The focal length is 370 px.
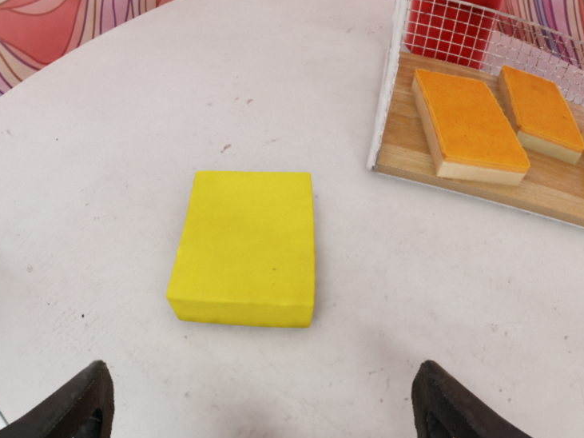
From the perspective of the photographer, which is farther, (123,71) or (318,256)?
(123,71)

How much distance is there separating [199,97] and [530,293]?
0.992 ft

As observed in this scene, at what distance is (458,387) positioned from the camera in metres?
0.079

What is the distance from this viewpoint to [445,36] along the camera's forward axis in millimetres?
330

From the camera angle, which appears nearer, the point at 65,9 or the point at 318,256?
the point at 318,256

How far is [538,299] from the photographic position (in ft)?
0.620

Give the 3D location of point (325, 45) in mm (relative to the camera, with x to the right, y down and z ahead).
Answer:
(40, -194, 378)

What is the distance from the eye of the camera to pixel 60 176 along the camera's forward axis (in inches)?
9.63

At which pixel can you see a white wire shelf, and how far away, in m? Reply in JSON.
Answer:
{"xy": [552, 196], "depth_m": 0.224}

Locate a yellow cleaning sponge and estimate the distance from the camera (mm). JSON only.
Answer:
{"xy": [232, 264], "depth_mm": 170}

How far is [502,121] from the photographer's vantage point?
24.2 centimetres

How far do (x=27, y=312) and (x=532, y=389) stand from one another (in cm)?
29.2

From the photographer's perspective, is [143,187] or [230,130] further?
[230,130]

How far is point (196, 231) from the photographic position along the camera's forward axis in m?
0.181

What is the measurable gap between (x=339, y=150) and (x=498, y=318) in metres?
0.160

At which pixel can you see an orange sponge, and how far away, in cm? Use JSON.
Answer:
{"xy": [537, 113], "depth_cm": 25.5}

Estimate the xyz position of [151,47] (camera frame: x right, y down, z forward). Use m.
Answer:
(-0.166, -0.204, 0.379)

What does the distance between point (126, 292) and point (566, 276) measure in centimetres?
27.8

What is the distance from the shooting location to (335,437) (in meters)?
0.147

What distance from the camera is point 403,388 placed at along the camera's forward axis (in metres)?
0.161
